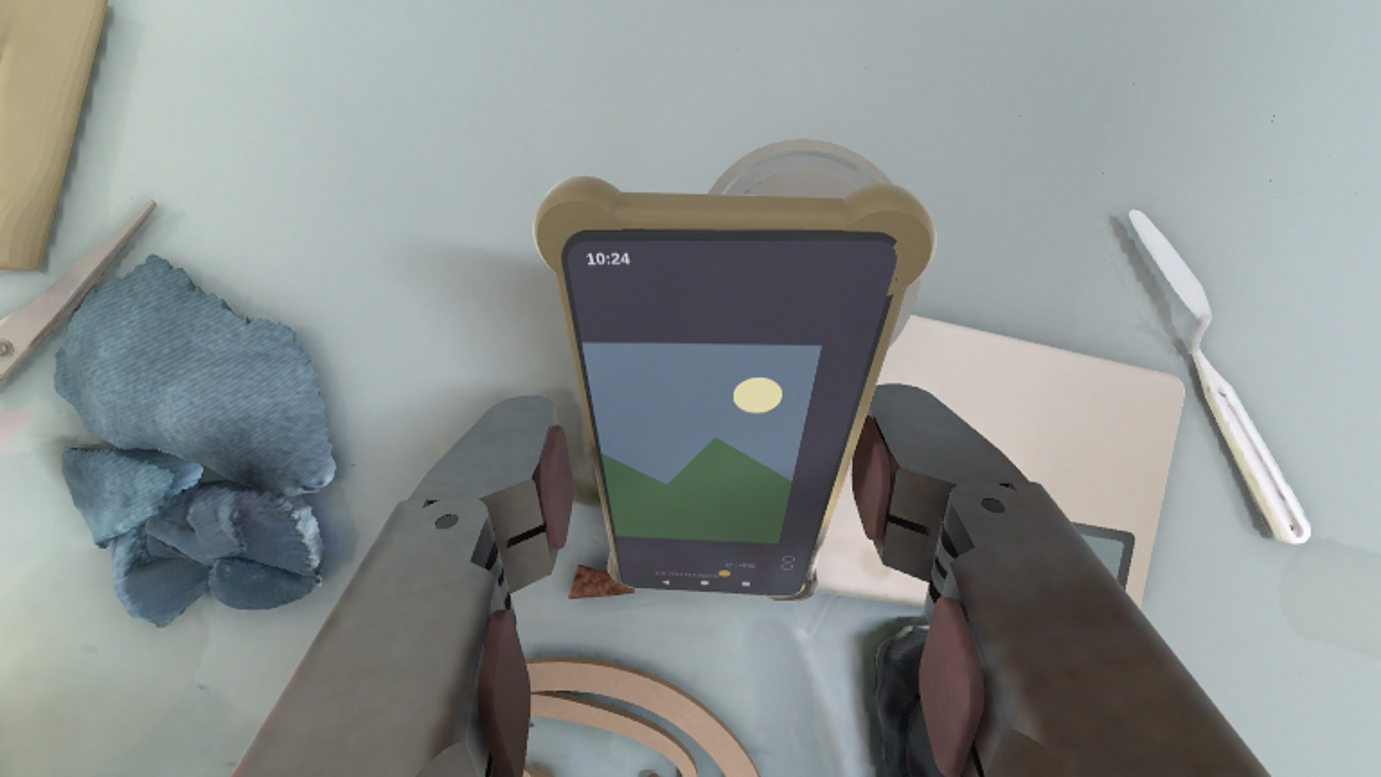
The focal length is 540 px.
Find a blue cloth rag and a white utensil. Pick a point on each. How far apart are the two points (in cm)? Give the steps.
Blue cloth rag: pixel (258, 389), depth ≈ 18.5 cm
White utensil: pixel (1279, 520), depth ≈ 26.6 cm
Difference in the image plane ≈ 43.9 cm
Depth difference = 26.6 − 18.5 = 8.1 cm
Total distance = √(difference in the image plane² + depth difference²) = √(43.9² + 8.1²) = 44.6 cm
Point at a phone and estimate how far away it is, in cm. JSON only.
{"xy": [716, 348], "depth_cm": 12.7}
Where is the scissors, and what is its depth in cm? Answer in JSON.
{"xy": [89, 272], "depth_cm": 18.9}
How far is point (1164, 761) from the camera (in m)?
0.073
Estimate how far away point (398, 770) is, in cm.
7.5
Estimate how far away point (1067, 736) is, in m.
0.076
